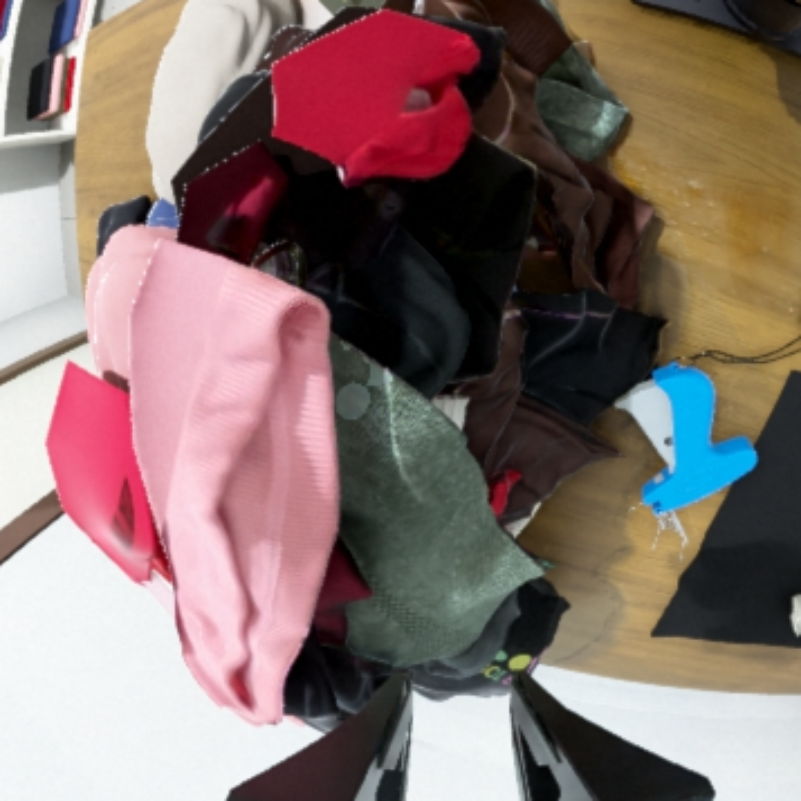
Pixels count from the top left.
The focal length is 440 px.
For the crimson garment @ (339, 99), what's the left/right correction for the gripper in centimetres?
3.9 cm left
How far do I shift left or right to line up with the pink garment @ (245, 344) in centimetres?
7.4 cm left
How far is the point at (129, 236) laterally from where the fingertips are in centimetres?
23.3 cm left
need to line the fingers up with the point at (586, 490), which way, left or right?
Right
Determine if the end effector, advanced 1 cm along its pointing direction, would still be short of the pink garment @ (245, 344).
Yes
